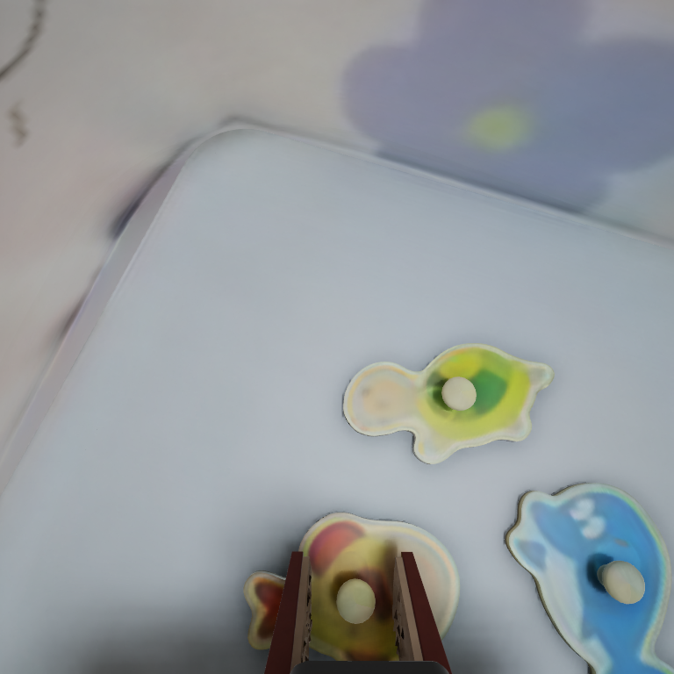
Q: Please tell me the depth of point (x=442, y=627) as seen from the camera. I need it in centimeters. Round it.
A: Depth: 14 cm.
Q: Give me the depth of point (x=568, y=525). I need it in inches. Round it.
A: About 6 in.
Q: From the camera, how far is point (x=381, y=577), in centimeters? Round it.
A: Roughly 15 cm from the viewpoint.
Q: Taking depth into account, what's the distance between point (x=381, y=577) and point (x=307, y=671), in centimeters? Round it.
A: Approximately 9 cm.
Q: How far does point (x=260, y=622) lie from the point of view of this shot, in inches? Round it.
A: The camera is 6 in from point (x=260, y=622).
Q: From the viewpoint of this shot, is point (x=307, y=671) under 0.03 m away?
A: No.
